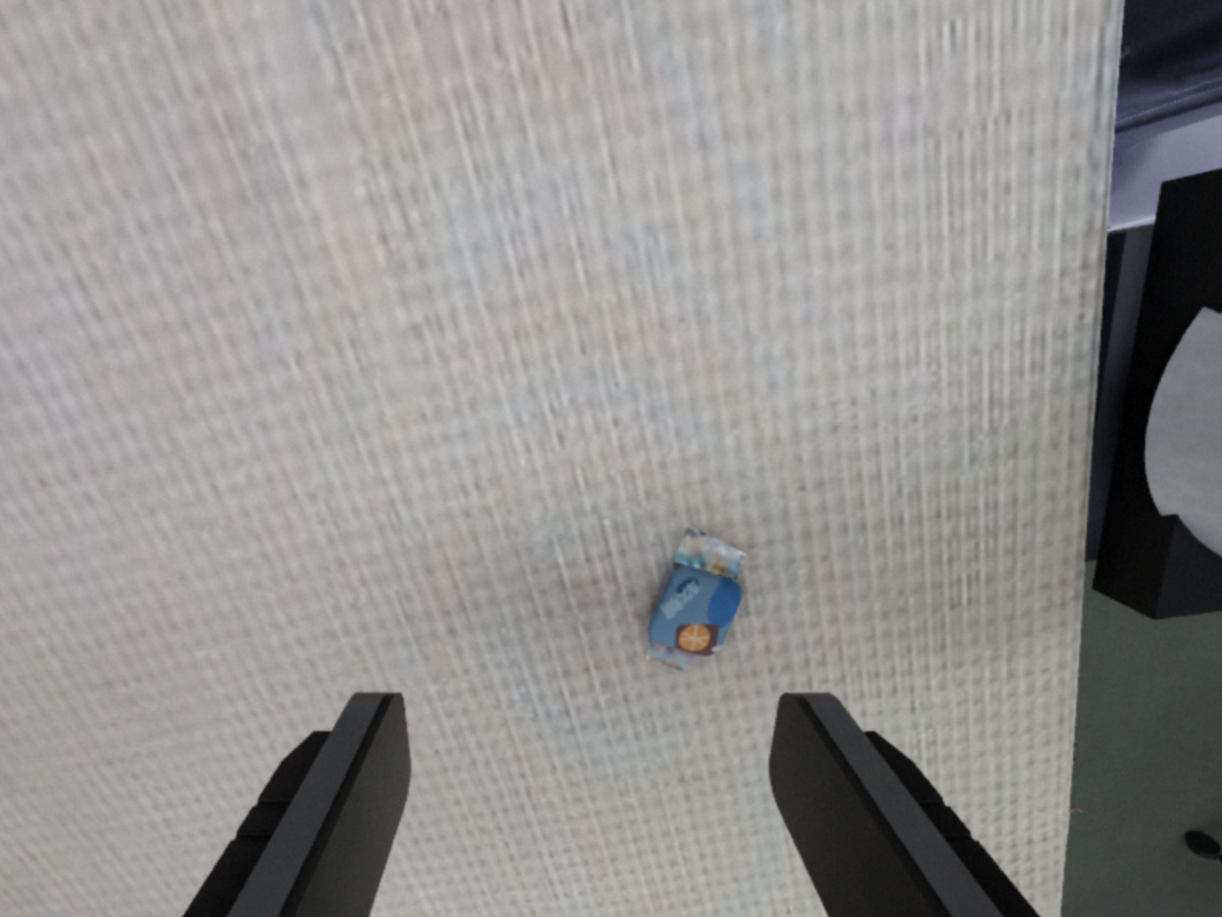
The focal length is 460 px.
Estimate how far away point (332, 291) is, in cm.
17.6
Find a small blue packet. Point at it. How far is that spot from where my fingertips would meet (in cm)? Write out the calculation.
Where the fingertips would meet: pixel (591, 740), depth ~ 7.6 cm
Small blue packet: pixel (686, 610), depth ~ 20.4 cm
Forward = object depth - fingertip depth = 20.4 - 7.6 = 12.8 cm
Right of the fingertips ~ 5.2 cm
Down from the fingertips ~ 2.2 cm
Distance = sqrt(forward**2 + right**2 + down**2) = sqrt(12.8**2 + 5.2**2 + 2.2**2) = 14.0 cm
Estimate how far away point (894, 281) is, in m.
0.17
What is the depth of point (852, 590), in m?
0.21
